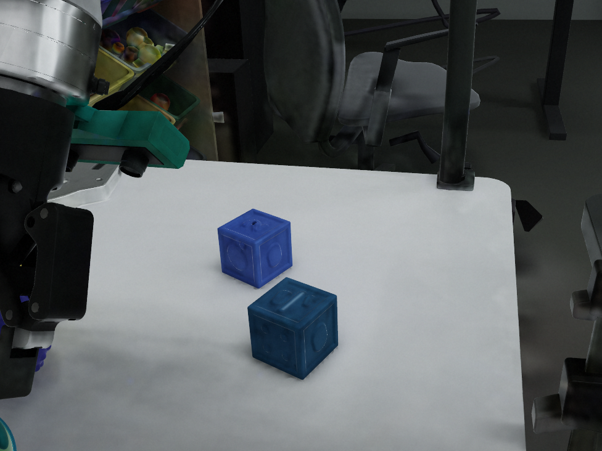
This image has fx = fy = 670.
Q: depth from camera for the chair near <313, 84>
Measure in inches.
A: 78.1
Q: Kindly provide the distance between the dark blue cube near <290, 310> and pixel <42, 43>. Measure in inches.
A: 11.2
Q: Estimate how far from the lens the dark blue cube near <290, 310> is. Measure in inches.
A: 21.4
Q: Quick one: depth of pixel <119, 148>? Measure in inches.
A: 17.1
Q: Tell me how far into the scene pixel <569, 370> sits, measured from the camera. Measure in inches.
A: 17.4
